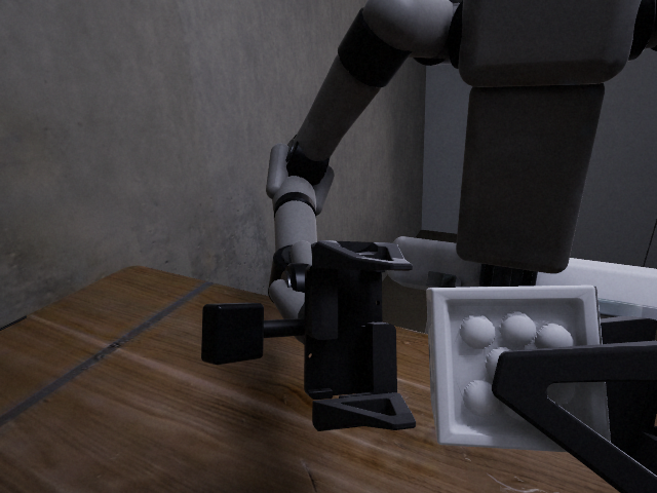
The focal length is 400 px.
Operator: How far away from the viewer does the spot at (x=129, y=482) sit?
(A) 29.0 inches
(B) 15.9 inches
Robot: B
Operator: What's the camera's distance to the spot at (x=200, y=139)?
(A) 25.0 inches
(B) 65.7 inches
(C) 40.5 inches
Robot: C
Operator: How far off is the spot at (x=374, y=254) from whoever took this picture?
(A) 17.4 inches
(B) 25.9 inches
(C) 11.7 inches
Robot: C
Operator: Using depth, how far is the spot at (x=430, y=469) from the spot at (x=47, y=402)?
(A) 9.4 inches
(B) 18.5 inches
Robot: B
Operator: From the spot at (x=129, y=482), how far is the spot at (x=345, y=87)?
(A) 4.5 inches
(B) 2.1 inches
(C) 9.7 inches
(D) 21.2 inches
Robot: D
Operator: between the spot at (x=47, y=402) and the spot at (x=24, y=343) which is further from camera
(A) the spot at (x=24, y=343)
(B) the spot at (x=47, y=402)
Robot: A
